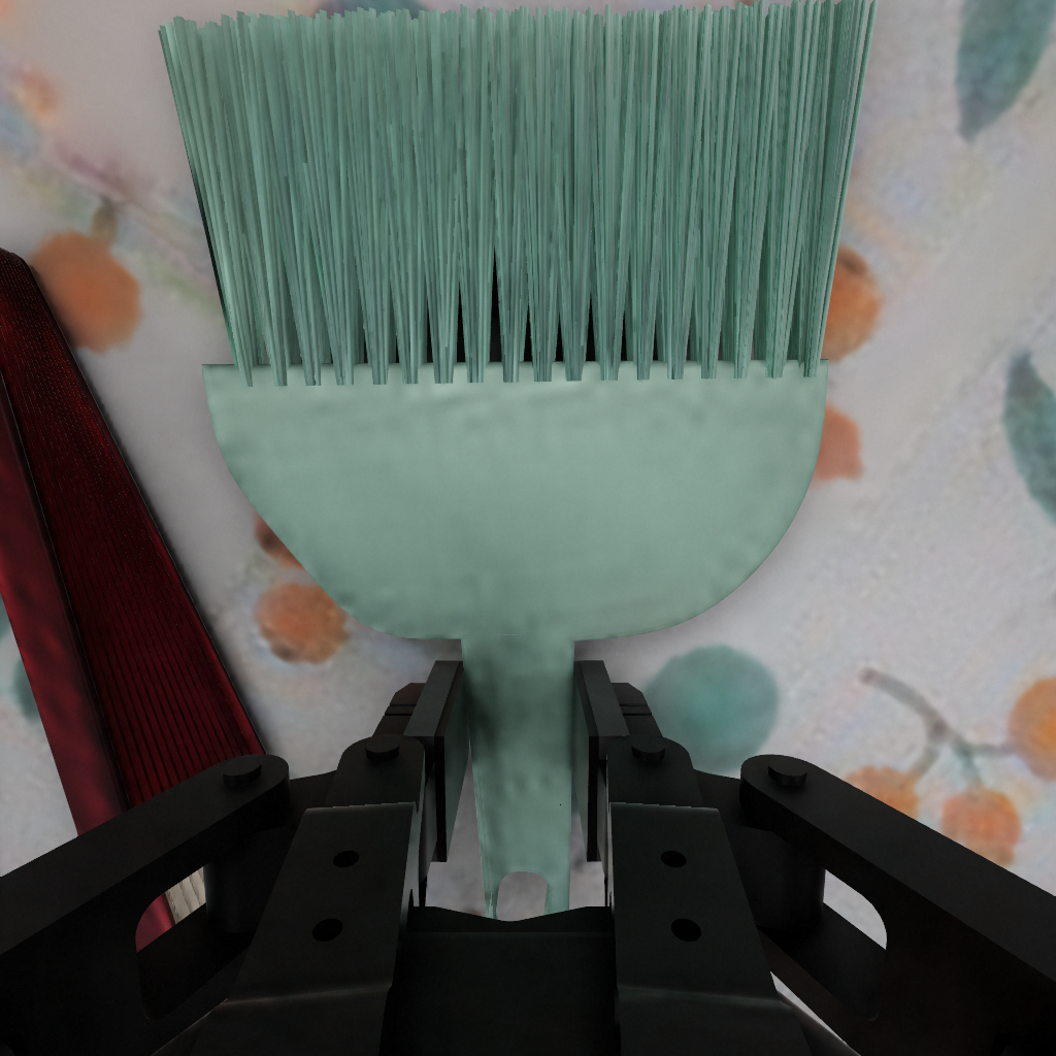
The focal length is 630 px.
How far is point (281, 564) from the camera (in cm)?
15.0
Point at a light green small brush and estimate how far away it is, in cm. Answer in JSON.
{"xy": [564, 161], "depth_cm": 11.1}
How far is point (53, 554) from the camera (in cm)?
12.8
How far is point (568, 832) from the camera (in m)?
0.134
